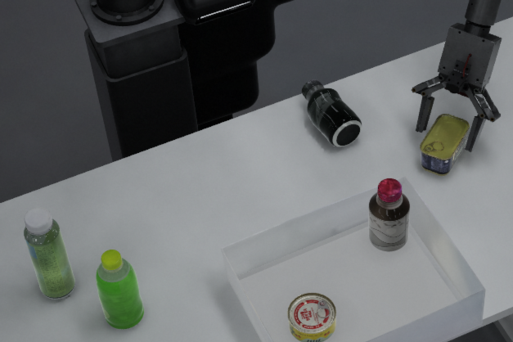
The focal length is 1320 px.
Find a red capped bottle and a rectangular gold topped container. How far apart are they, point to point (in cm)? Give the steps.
Red capped bottle: at (393, 231), depth ≈ 210.8 cm
Rectangular gold topped container: at (447, 145), depth ≈ 224.5 cm
Difference across the image ≈ 17.3 cm
Depth difference = 224.5 - 210.8 = 13.7 cm
Straight-line distance = sqrt(difference across the image^2 + depth difference^2) = sqrt(17.3^2 + 13.7^2) = 22.1 cm
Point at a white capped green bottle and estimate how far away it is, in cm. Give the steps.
Position in the image: (51, 239)
Opposite edges: (33, 265), (67, 254)
Apparent size = sqrt((67 - 33)^2 + (265 - 254)^2) = 36 px
Physical size ≈ 5.4 cm
Distance = focal length * physical size / apparent size = 1320 * 5.4 / 36 = 198.0 cm
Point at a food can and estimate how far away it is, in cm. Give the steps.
Position in the image: (308, 326)
Opposite edges: (288, 318), (336, 318)
Apparent size = 336 - 288 = 48 px
Physical size ≈ 7.5 cm
Distance = focal length * physical size / apparent size = 1320 * 7.5 / 48 = 206.2 cm
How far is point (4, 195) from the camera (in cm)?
329.9
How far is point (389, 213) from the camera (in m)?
2.08
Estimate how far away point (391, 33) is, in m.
3.63
